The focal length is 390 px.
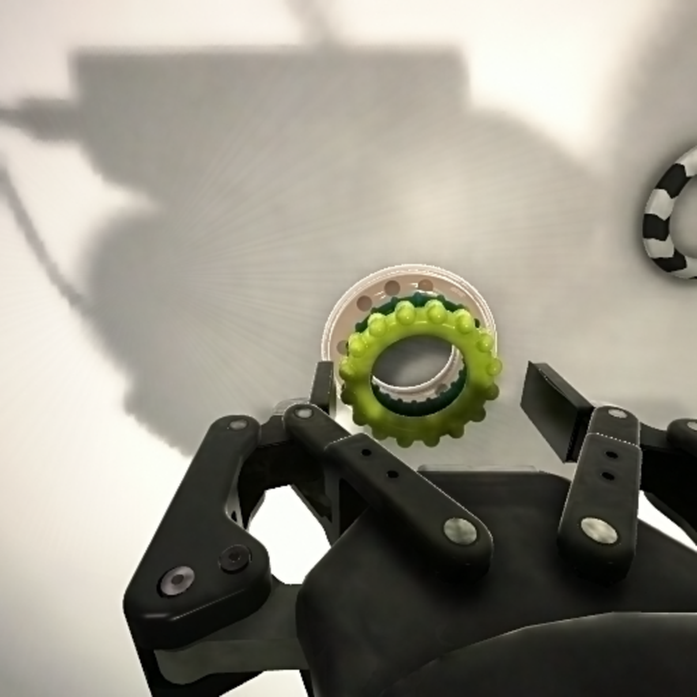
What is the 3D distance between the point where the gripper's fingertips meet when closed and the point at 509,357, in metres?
0.061

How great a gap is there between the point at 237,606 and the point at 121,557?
0.256 m

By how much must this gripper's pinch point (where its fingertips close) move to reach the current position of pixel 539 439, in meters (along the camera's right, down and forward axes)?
(0.077, 0.042, 0.054)

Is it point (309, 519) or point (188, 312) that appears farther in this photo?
point (309, 519)

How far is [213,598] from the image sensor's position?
0.212ft

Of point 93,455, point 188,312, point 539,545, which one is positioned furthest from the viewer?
point 93,455

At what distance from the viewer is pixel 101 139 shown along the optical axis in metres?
0.165

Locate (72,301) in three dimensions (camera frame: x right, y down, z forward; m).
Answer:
(-0.136, -0.023, 0.192)

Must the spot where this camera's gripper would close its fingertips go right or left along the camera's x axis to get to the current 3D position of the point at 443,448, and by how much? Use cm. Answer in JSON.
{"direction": "right", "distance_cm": 2.2}

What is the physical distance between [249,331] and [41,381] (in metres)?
0.119

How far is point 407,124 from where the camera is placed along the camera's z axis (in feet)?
0.533

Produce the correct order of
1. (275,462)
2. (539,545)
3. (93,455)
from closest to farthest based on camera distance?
1. (539,545)
2. (275,462)
3. (93,455)

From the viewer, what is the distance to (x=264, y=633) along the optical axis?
6.7 cm

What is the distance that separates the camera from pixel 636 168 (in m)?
0.169

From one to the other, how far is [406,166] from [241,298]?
98 mm

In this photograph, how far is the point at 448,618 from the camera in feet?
0.209

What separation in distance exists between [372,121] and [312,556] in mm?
257

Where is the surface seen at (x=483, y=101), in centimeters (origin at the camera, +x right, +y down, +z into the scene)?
(5.5, -10.1, 15.9)

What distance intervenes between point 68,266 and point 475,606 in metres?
0.213

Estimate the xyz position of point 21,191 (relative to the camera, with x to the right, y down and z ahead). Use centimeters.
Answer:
(-14.5, -7.0, 17.3)

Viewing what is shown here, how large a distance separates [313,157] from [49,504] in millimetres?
261

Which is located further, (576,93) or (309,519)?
(309,519)

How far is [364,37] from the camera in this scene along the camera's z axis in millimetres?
151

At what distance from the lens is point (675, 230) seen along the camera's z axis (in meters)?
0.180

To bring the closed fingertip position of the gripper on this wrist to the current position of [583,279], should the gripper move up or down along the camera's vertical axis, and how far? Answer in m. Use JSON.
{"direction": "up", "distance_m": 0.043}

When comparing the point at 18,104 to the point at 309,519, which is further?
the point at 309,519

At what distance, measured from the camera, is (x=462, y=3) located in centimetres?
14.7
